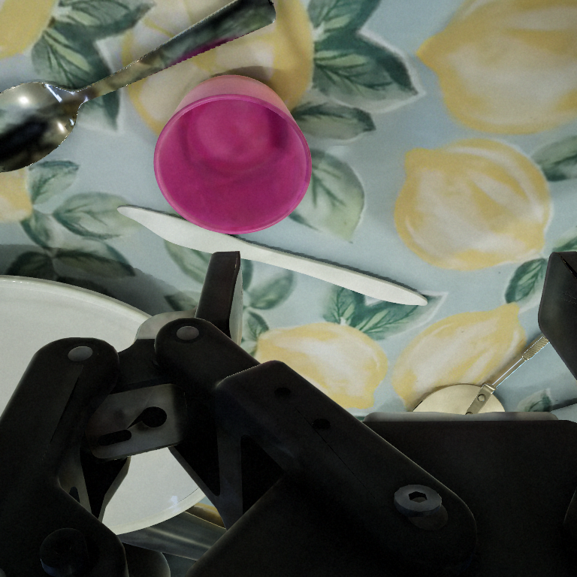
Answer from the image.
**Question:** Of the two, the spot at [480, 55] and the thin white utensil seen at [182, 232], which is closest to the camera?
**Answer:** the spot at [480, 55]

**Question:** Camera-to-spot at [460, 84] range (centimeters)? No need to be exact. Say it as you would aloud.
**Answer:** twenty-six centimetres

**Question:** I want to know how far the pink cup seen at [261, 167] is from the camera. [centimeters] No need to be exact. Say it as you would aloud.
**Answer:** twenty-eight centimetres

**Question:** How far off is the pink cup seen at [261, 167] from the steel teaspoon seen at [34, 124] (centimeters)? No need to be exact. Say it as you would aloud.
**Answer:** nine centimetres

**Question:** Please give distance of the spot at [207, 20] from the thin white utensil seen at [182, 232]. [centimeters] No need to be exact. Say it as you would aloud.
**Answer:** ten centimetres

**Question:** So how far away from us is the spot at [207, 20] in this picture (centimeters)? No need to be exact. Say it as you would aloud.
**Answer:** twenty-four centimetres

